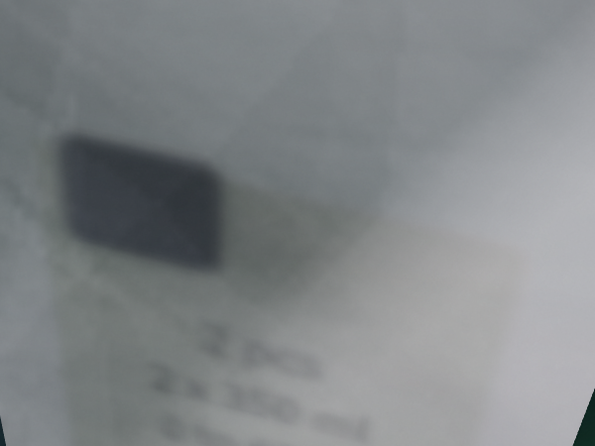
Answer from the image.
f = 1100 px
Prompt: Say the depth of pixel (81, 312). Answer in centimeters.
Response: About 15.7 cm.

Prompt: Which of these two is further from the camera: pixel (82, 53), pixel (16, 251)?
Response: Pixel (16, 251).

Prompt: Camera-to-pixel (506, 248) range, in centimeters?
Response: About 12.8 cm.

